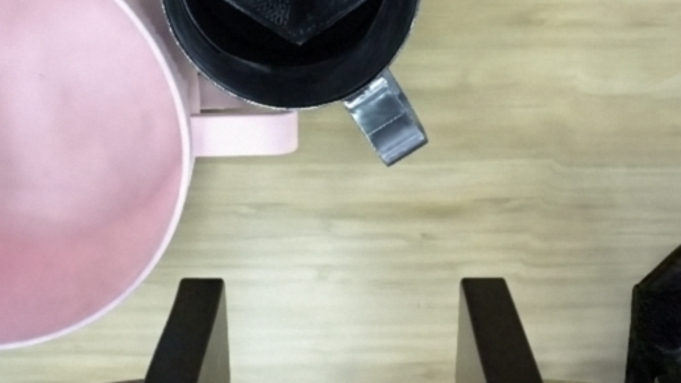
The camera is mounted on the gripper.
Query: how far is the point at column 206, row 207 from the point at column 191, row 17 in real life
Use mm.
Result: Roughly 90 mm
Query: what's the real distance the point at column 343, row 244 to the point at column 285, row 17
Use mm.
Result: Roughly 93 mm
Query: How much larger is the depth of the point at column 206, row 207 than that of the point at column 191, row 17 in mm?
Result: Roughly 68 mm
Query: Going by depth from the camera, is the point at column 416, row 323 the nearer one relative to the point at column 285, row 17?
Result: No
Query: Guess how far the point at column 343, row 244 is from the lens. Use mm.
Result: Roughly 342 mm
